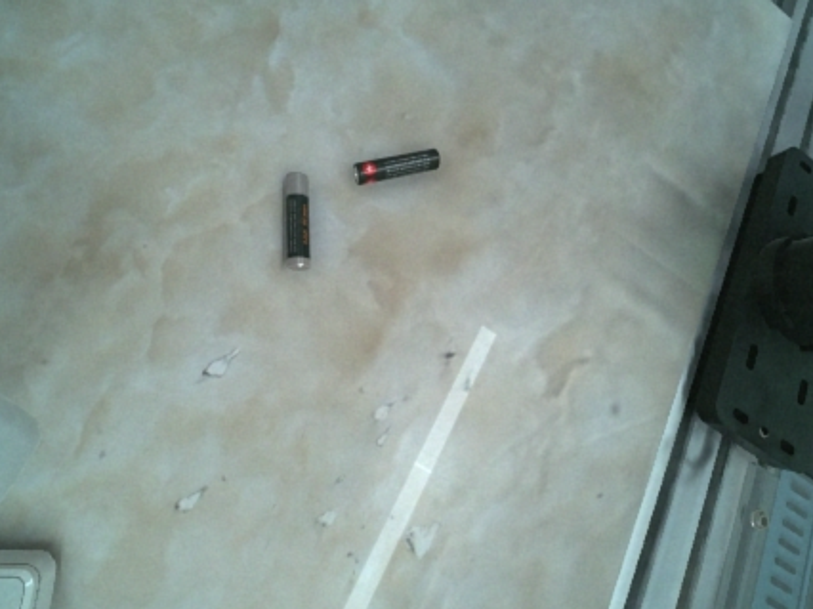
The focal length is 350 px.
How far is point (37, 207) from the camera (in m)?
0.137
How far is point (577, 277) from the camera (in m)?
0.192
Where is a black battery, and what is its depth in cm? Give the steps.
Pixel: (382, 174)
Edge pixels: (353, 175), (440, 157)
Apparent span = √((440 − 353)² + (175 − 157)²) = 89 px
Physical span ≈ 4.5 cm
Distance from the camera = focal length × physical span / apparent span = 350 × 4.5 / 89 = 17.7 cm
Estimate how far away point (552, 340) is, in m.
0.183
